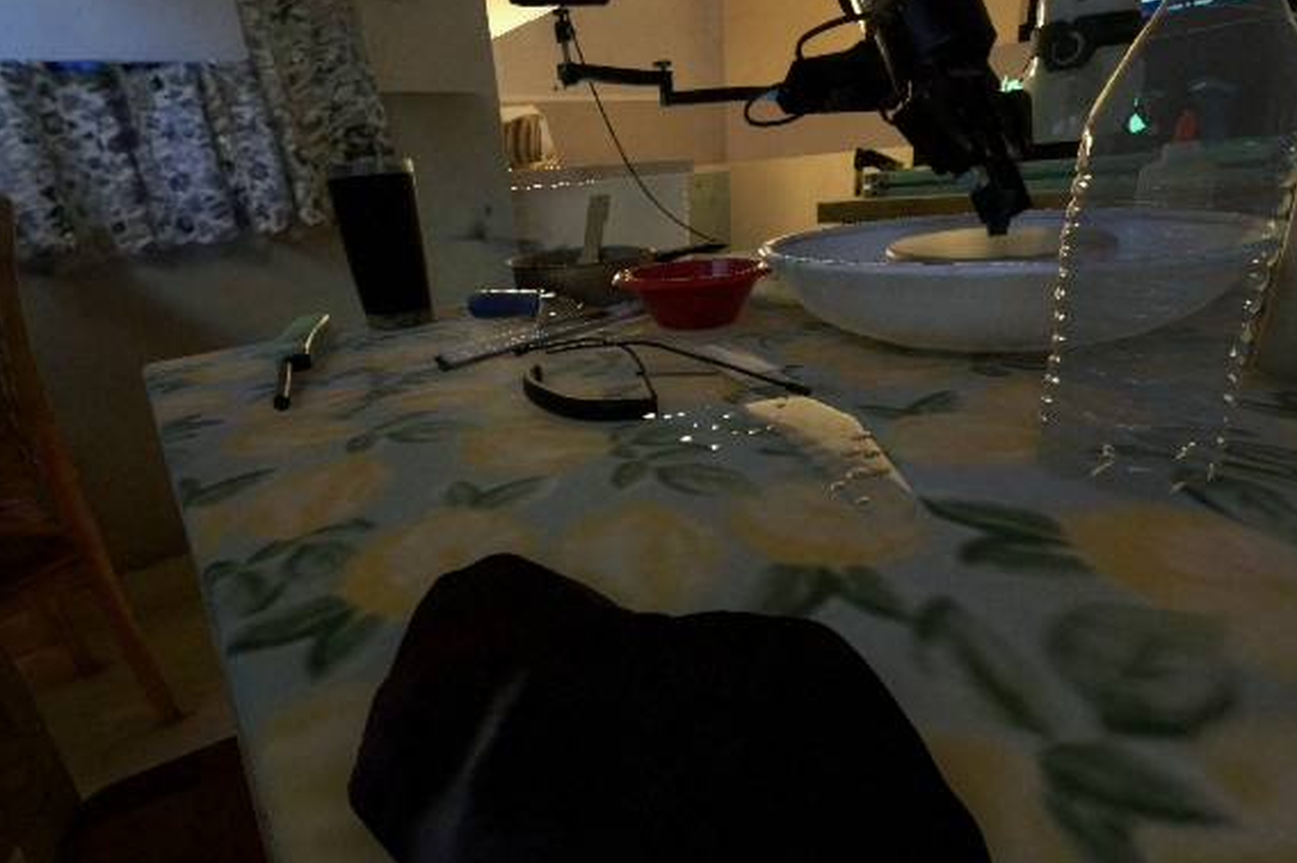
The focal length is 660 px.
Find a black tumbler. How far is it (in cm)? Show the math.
Position in the image: (391, 202)
Endpoints: (366, 160), (400, 330)
Span in pixels = √((400 − 366)² + (330 − 160)²) = 173 px
Actual span ≈ 17.0 cm
Distance from the camera = focal length × actual span ÷ span in pixels = 660 × 17.0 ÷ 173 = 64.9 cm
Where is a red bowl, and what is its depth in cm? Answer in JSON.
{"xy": [690, 288], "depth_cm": 55.8}
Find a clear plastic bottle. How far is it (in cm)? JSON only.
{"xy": [1165, 231], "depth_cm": 22.2}
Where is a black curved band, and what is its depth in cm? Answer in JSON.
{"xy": [631, 412], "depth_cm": 38.8}
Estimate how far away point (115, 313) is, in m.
1.435
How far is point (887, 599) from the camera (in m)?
0.213
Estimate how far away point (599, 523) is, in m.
0.278
